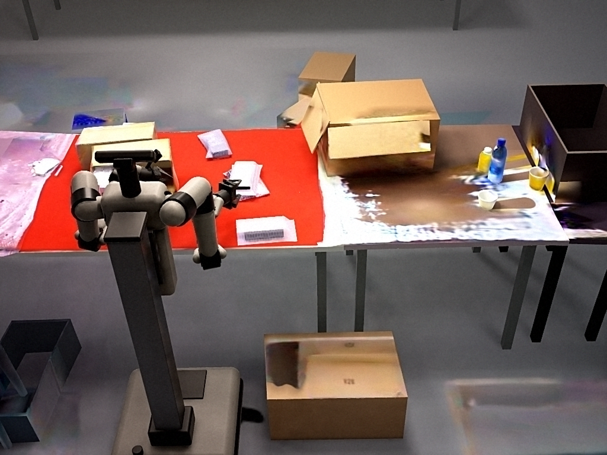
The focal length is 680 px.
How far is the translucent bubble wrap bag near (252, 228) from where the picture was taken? 2.70m
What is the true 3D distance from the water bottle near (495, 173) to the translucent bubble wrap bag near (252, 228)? 1.09m
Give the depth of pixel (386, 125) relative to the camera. 2.88m
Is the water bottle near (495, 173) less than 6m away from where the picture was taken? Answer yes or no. yes
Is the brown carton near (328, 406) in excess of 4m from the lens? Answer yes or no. no
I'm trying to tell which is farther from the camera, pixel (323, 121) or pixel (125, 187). pixel (323, 121)
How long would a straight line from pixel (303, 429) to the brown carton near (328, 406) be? 0.18m
